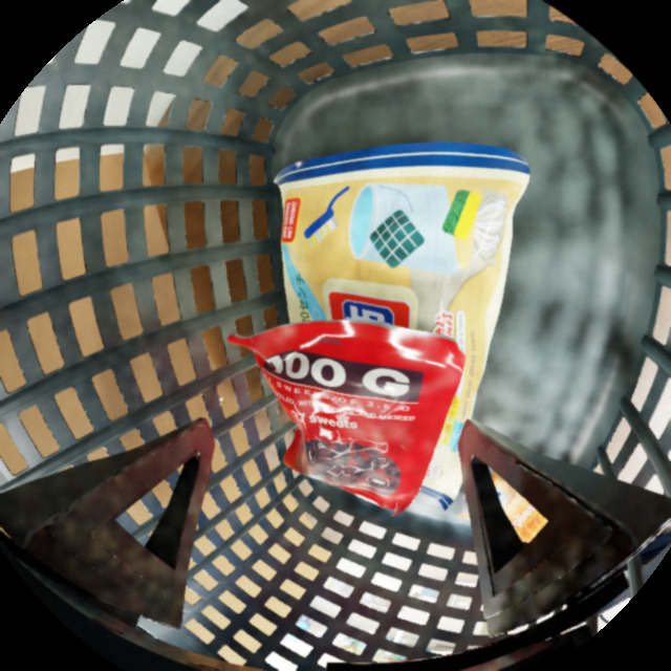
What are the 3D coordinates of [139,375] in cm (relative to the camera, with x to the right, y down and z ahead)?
(-23.3, 4.8, 26.5)

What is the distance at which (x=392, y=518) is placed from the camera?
22.1cm

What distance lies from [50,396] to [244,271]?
0.427 ft

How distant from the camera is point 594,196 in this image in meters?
0.079

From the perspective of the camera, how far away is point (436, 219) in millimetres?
92

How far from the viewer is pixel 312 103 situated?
0.424ft

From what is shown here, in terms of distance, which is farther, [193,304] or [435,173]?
[193,304]

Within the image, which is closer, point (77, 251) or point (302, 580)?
point (302, 580)

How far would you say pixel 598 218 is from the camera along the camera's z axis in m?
0.082

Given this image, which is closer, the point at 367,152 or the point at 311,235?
the point at 367,152

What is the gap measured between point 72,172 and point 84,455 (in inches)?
15.51

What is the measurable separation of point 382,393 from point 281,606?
19.00 inches

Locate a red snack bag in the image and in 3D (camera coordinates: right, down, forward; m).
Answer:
(390, 393), at (0.023, 0.024, 0.109)

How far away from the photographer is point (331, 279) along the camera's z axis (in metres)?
0.128

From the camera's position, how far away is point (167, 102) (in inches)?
8.90

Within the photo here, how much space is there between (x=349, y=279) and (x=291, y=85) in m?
0.125

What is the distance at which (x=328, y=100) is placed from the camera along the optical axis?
4.99 inches

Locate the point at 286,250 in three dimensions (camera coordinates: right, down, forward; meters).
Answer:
(-0.027, -0.047, 0.144)

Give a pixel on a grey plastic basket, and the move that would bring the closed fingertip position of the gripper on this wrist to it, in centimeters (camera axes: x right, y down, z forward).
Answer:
(608,196), offset (13.7, -10.8, -1.8)
